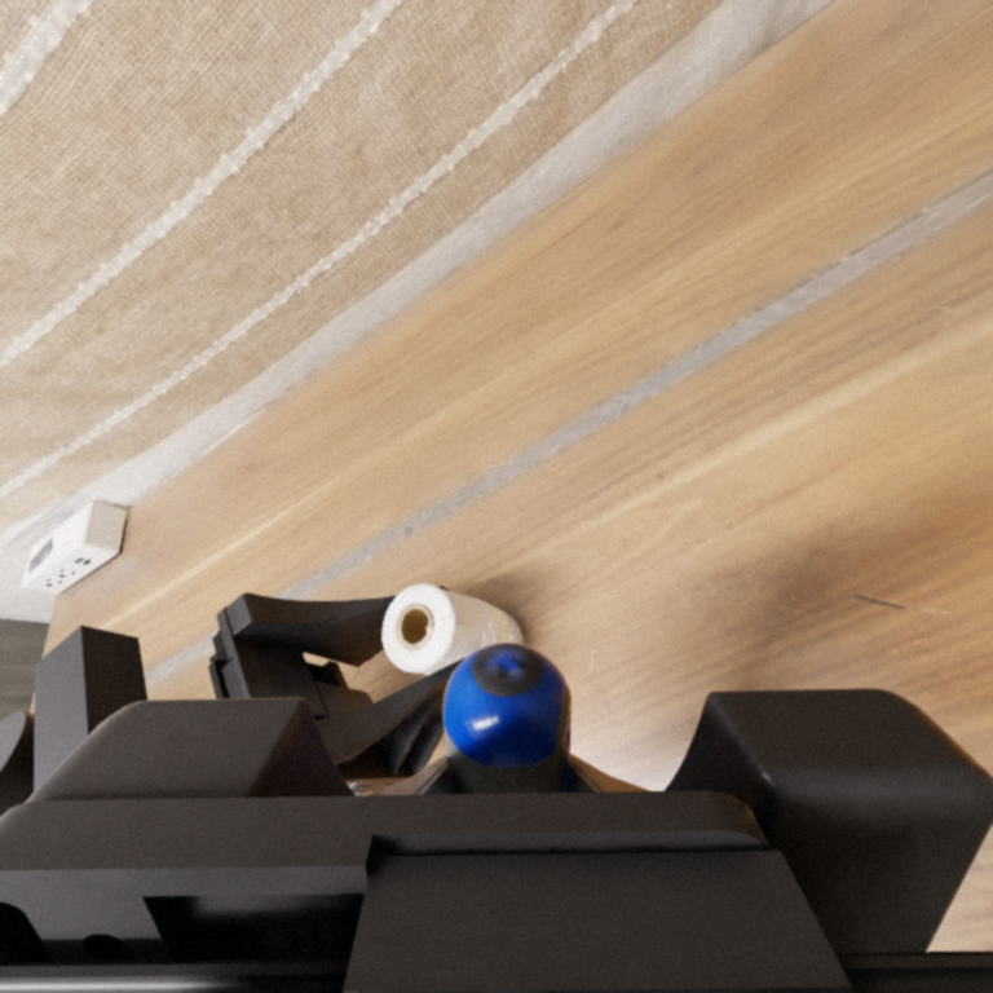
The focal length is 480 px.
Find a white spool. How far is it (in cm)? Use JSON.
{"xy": [451, 629], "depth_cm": 25.5}
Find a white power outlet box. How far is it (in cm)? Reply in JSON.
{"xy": [53, 559], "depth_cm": 63.1}
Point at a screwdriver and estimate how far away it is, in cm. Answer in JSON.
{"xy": [489, 753], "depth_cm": 11.0}
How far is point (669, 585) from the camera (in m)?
0.31
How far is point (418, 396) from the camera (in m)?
0.48
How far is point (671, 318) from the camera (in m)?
0.38
